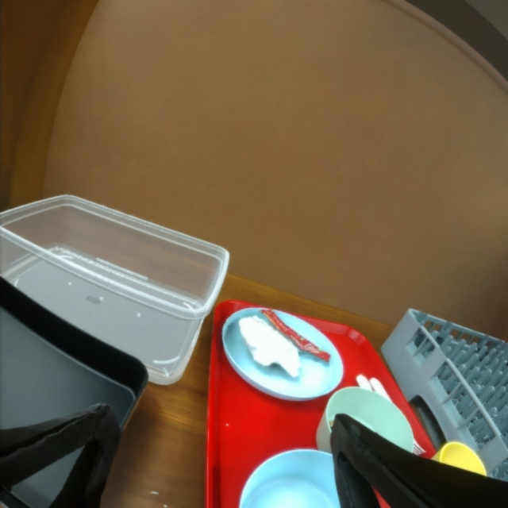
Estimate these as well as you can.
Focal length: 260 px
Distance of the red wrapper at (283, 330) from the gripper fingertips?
31.2 centimetres

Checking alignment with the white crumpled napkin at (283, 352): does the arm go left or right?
right

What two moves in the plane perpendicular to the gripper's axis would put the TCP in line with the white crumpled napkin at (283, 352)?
5.1 centimetres to the right, 10.5 centimetres down

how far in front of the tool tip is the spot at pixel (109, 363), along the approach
14.1 centimetres

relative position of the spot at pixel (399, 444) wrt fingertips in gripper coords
18.1 centimetres to the right, 18.0 centimetres down, 11.7 centimetres forward

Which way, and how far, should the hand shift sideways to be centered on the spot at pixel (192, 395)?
5.6 centimetres to the left

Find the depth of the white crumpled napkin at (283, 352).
32.8 centimetres

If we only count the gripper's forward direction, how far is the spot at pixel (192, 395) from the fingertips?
16.7 centimetres

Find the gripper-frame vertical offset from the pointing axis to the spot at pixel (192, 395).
12.0 centimetres down

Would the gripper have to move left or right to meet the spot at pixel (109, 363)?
left

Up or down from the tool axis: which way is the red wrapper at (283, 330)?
down

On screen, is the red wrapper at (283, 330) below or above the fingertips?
above

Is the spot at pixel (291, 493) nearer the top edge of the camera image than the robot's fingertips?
no

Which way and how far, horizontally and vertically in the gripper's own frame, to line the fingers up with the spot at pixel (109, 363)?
13.5 centimetres to the left, 7.1 centimetres down

